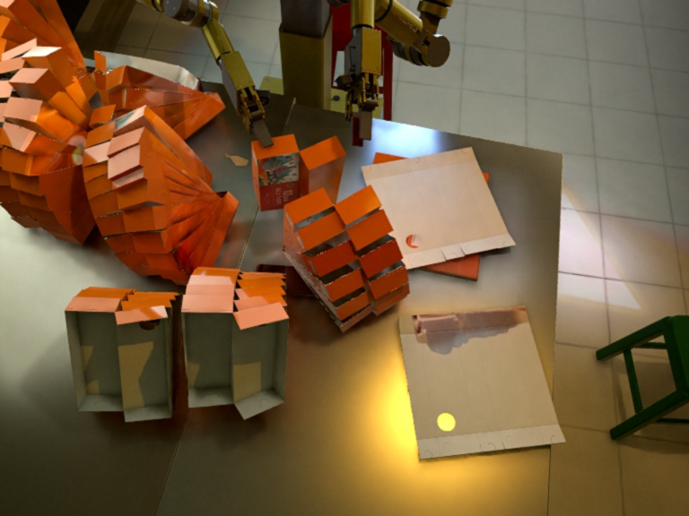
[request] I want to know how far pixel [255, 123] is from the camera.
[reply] 4.0 feet
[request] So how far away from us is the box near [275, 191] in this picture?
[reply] 4.4 feet
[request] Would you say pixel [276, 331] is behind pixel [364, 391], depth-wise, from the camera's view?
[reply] No
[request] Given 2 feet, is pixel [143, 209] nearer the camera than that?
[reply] No
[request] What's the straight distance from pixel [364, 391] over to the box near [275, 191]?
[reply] 1.6 feet
